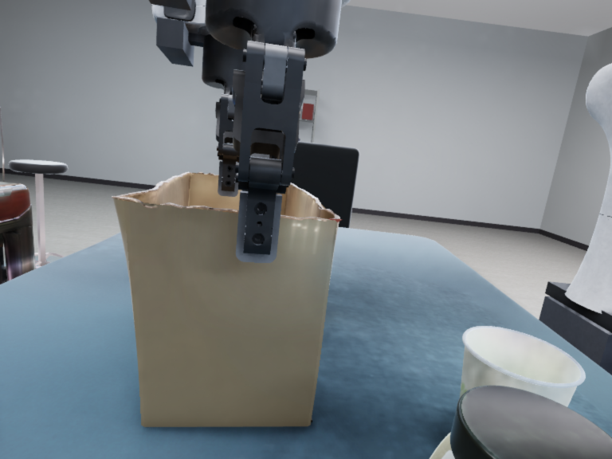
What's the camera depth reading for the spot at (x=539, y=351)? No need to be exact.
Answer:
28 cm.
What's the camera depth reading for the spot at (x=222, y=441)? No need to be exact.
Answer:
26 cm.
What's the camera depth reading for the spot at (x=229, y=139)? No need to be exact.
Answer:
41 cm.
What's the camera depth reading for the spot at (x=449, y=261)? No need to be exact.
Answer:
81 cm.
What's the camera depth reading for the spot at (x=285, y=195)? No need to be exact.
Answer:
47 cm.
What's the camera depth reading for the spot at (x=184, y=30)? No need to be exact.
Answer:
37 cm.
